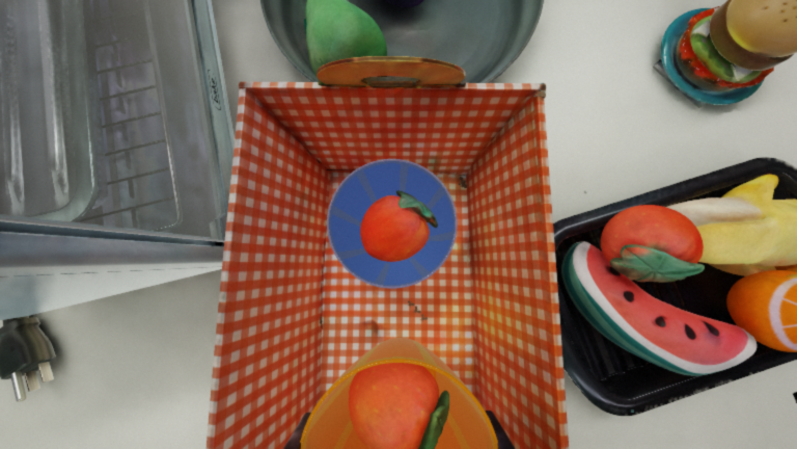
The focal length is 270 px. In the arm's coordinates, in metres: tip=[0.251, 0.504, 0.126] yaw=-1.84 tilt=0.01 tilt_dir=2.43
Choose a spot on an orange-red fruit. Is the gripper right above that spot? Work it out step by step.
Orange-red fruit: at (402, 229)
Spot straight below the gripper: (399, 385)
Gap right in the picture: about 0.002 m
Gap up in the picture: about 0.100 m
Picture right, in the arm's axes = (cos(yaw), sin(yaw)) = (cos(-1.84), sin(-1.84)) = (-0.266, -0.964)
Picture up, in the arm's axes = (-sin(yaw), cos(yaw)) = (0.964, -0.266)
Move = gap right * picture right + gap up * picture up = 0.002 * (-0.266, -0.964) + 0.100 * (0.964, -0.266) = (0.096, -0.029) m
Target = tip + move = (0.251, 0.504) + (0.096, -0.029) = (0.347, 0.475) m
Length of the move = sqrt(0.096^2 + (-0.029)^2) = 0.100 m
Lined up (within 0.02 m)? 0.100 >= 0.02, so no
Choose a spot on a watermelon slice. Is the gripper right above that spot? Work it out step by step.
Watermelon slice: at (665, 339)
Spot straight below the gripper: (399, 385)
Gap right in the picture: about 0.186 m
Gap up in the picture: about 0.026 m
Picture right, in the arm's axes = (cos(yaw), sin(yaw)) = (cos(-1.84), sin(-1.84)) = (-0.266, -0.964)
Picture up, in the arm's axes = (-sin(yaw), cos(yaw)) = (0.964, -0.266)
Move = gap right * picture right + gap up * picture up = 0.186 * (-0.266, -0.964) + 0.026 * (0.964, -0.266) = (-0.024, -0.186) m
Target = tip + move = (0.251, 0.504) + (-0.024, -0.186) = (0.227, 0.318) m
Length of the move = sqrt((-0.024)^2 + (-0.186)^2) = 0.188 m
Lined up (within 0.02 m)? 0.188 >= 0.02, so no
